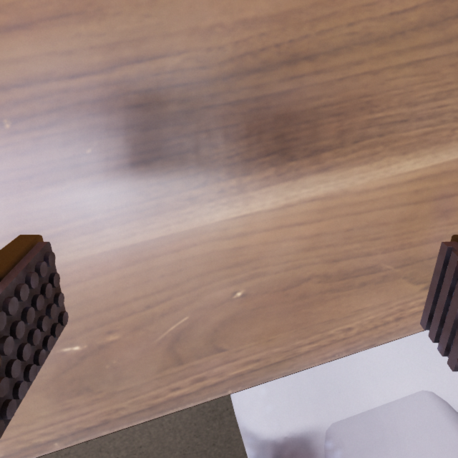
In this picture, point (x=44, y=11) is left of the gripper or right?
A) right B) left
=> B
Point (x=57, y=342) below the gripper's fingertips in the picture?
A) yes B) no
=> A
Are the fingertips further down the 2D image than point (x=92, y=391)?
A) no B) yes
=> A
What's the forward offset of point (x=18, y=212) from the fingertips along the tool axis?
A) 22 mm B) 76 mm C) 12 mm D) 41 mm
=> B
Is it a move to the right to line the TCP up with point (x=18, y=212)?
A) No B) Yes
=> A
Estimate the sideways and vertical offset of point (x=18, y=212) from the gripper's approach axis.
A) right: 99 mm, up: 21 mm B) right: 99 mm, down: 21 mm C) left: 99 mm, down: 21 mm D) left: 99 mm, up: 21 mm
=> C
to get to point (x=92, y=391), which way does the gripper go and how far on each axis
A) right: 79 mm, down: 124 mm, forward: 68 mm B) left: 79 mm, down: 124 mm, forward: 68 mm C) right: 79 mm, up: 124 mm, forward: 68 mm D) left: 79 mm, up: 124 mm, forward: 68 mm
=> B
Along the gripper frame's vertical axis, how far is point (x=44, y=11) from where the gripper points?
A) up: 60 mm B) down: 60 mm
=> A
